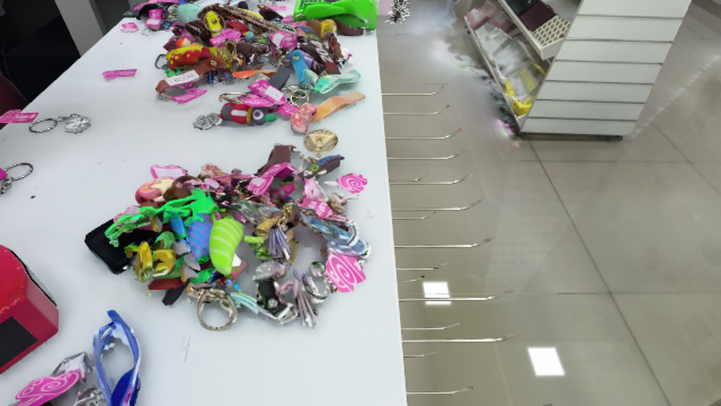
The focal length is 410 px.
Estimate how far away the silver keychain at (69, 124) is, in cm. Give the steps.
Actual size ≈ 7.4 cm
Edges: (31, 124), (91, 124)
Apparent size = 91 - 31 = 60 px
Distance = focal length * actual size / apparent size = 410 * 7.4 / 60 = 50.6 cm
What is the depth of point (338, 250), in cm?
35.0
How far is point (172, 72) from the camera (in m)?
0.59
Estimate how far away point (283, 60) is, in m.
0.60
